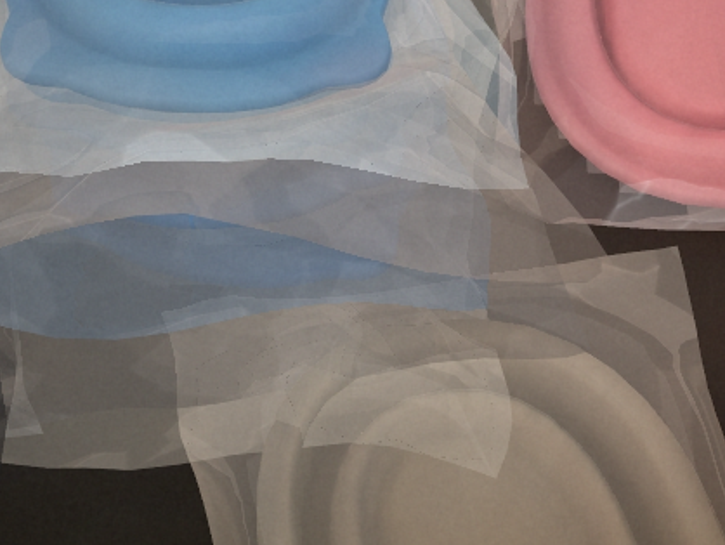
<question>Along the viewing direction, how far away is the bagged beige container at 443,422, in cm?</question>
<answer>40.3</answer>
<question>Along the viewing direction, how far away is the spot at pixel 172,483, in cm?</question>
<answer>40.9</answer>
<question>Along the viewing direction, how far away is the spot at pixel 101,528, in cm?</question>
<answer>39.9</answer>
<question>Along the viewing direction, how far away is the spot at pixel 144,533, in cm?</question>
<answer>39.9</answer>
<question>Along the viewing direction, how far away is the spot at pixel 143,525, in cm?</question>
<answer>40.1</answer>
<question>Along the viewing direction, how far away is the spot at pixel 701,308, in cm?</question>
<answer>45.5</answer>
<question>what depth is the spot at pixel 640,243 at
[cm]</question>
<answer>47.0</answer>
